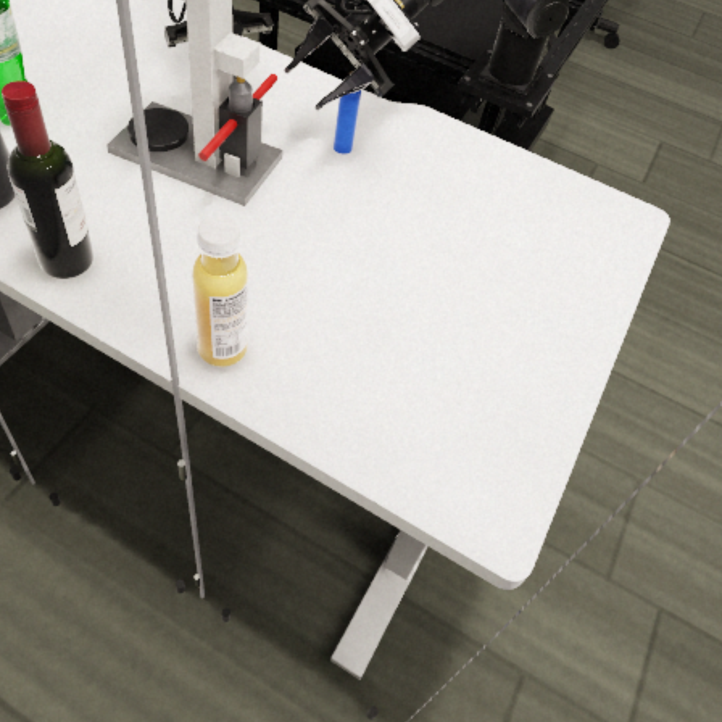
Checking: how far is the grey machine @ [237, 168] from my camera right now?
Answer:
Depth: 91.7 cm.
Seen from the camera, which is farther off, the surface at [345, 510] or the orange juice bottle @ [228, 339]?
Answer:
My answer is the surface at [345, 510].
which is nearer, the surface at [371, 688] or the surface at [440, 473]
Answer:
The surface at [440, 473], it seems.
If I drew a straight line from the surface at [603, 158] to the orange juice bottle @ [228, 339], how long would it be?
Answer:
Best guess: 188.6 cm.
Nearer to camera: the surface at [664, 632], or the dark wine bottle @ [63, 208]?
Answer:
the dark wine bottle @ [63, 208]
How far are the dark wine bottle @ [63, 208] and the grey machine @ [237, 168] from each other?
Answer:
Straight line: 25.1 cm.
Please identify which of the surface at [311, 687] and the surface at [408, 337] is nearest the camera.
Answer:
Should be the surface at [408, 337].
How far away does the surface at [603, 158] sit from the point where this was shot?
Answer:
The surface at [603, 158] sits about 227.3 cm away.
